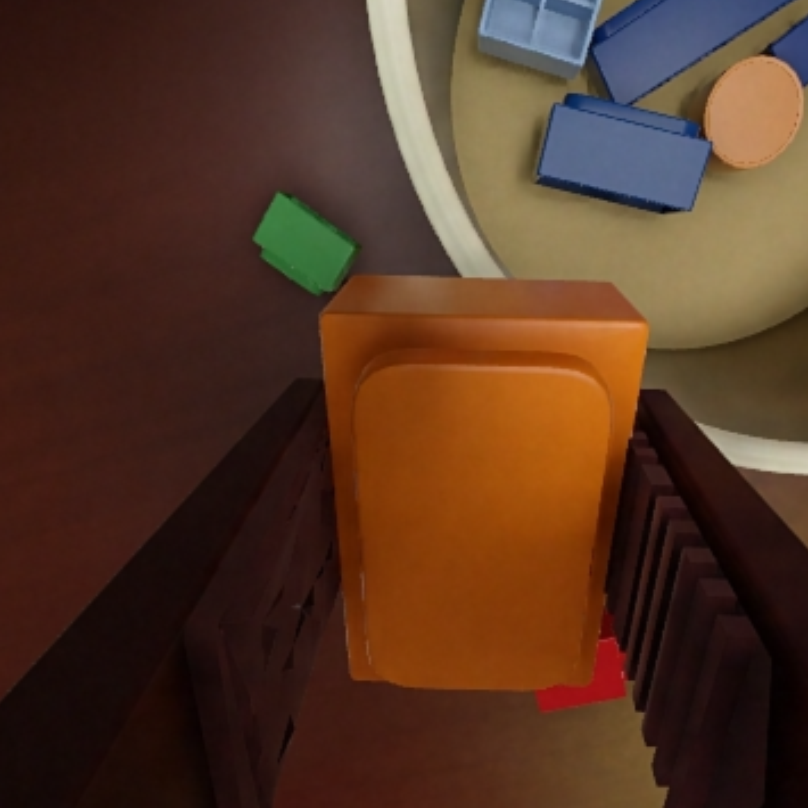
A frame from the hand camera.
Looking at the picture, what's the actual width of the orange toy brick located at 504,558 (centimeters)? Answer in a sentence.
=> I'd estimate 3.1 cm.
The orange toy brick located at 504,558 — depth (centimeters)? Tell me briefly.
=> Somewhere near 6.9 cm.
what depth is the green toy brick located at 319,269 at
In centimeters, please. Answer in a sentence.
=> I'd estimate 23.2 cm.
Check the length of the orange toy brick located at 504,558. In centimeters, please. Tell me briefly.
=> 4.8 cm.
